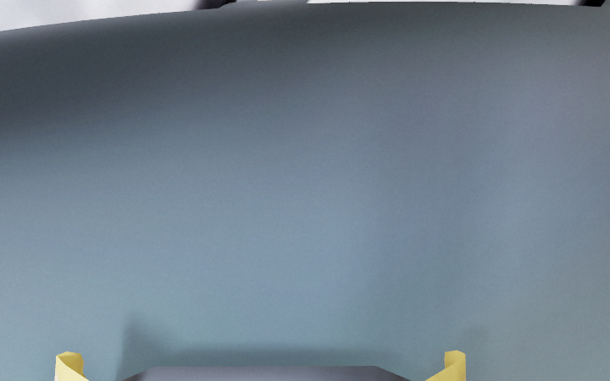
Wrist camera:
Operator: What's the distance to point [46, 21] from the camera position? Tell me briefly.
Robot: Looking through the camera, point [46, 21] is about 9 inches away.
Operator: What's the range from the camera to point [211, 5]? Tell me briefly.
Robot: Seen from the camera, point [211, 5] lies at a depth of 8 inches.
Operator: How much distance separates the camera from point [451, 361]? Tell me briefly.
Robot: Seen from the camera, point [451, 361] lies at a depth of 6 inches.
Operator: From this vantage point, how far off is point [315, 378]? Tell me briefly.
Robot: Point [315, 378] sits 6 inches from the camera.
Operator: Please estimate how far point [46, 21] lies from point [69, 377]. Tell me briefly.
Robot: Measured point to point, point [46, 21] and point [69, 377] are 4 inches apart.
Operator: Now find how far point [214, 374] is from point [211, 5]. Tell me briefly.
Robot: The straight-line distance between point [211, 5] and point [214, 374] is 4 inches.
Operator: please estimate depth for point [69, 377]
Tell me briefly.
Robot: From the lens, point [69, 377] is about 6 inches away.
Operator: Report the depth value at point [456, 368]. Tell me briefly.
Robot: The distance between the lens and point [456, 368] is 6 inches.
